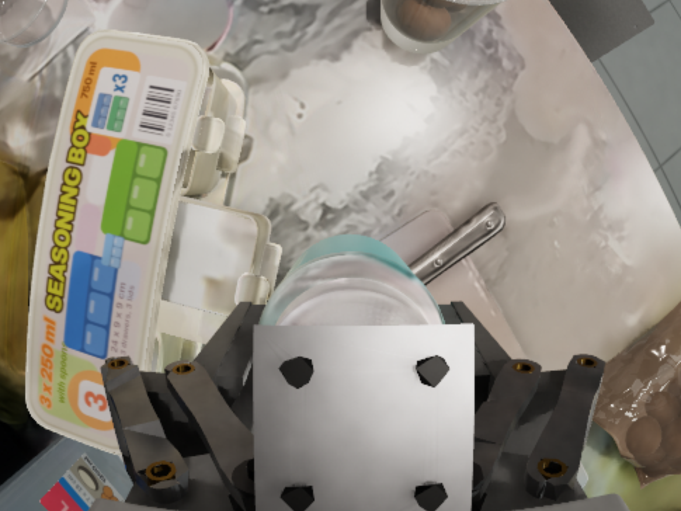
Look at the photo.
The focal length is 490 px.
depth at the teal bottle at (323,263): 15.3cm
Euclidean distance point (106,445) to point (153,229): 14.1cm
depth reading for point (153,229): 24.9cm
